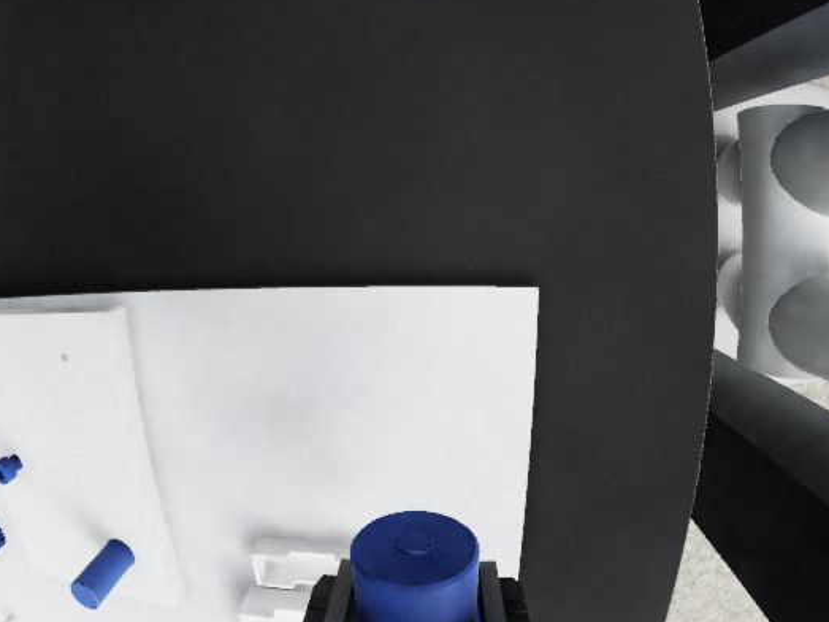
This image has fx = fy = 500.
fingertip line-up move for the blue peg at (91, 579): Left by 6 inches / down by 1 inch.
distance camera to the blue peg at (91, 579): 6 inches.
